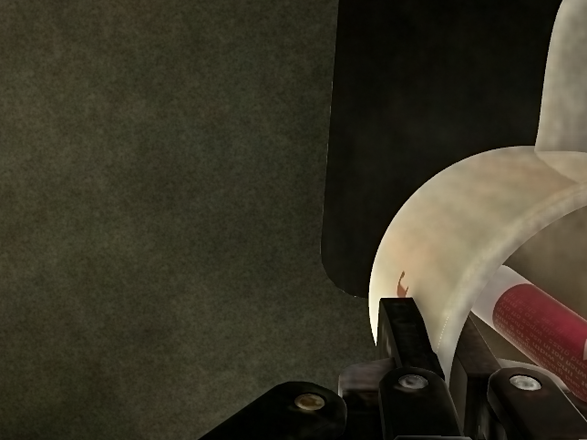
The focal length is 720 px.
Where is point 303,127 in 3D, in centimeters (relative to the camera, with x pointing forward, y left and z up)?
(105.5, -1.4, 13.5)

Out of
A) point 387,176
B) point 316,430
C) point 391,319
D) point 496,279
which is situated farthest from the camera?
point 387,176

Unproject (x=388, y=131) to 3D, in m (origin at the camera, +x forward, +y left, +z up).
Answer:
(0.295, -0.039, 0.036)

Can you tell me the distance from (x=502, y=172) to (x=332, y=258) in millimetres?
128

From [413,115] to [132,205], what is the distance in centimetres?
83.2

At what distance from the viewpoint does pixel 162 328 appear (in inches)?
42.84

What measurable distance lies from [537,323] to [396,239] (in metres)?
0.045

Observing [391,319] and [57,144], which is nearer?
[391,319]

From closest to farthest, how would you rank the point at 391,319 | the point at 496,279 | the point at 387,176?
the point at 391,319, the point at 496,279, the point at 387,176

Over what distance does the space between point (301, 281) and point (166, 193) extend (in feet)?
0.785

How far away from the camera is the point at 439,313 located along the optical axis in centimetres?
14.4

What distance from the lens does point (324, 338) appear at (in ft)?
3.538

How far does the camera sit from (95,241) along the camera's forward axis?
1.082 m

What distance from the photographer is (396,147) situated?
0.296 m

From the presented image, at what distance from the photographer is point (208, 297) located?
3.547ft

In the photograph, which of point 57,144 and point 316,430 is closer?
point 316,430

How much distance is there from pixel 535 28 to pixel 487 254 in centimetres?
18.2

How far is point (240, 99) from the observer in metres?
1.055

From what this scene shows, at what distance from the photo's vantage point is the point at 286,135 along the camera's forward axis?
3.466ft

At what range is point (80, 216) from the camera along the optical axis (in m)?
1.080

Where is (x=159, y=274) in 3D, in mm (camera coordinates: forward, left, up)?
(1082, 200, -82)

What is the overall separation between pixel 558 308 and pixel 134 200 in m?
0.929
